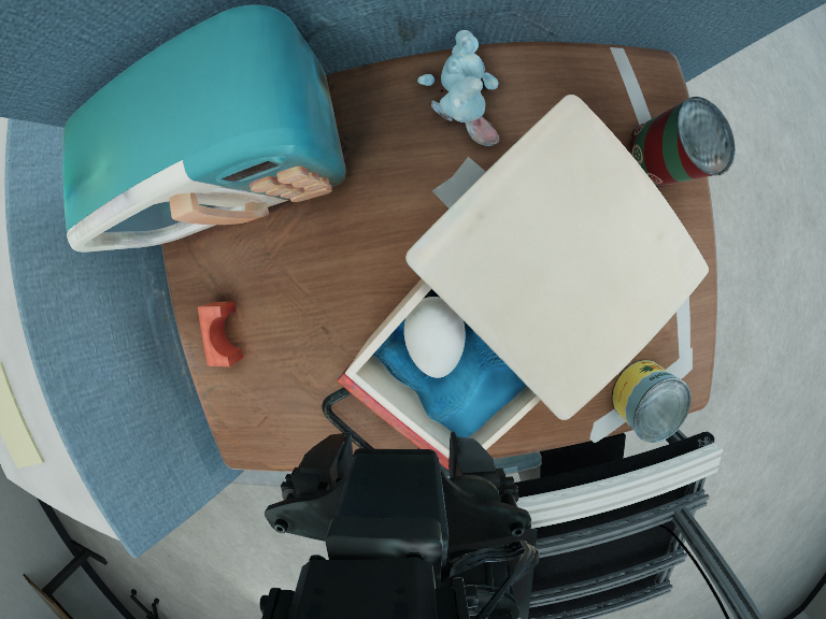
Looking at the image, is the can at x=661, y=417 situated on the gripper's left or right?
Right
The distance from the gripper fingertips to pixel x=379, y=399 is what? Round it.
6 centimeters
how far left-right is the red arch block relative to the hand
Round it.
19 centimeters to the left
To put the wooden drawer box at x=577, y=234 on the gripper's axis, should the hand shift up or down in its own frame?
Up
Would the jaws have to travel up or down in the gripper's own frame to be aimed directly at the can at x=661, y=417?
Down
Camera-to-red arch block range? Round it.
31 centimeters
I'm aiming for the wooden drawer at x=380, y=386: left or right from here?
Left
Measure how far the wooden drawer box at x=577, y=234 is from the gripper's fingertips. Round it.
15 centimeters
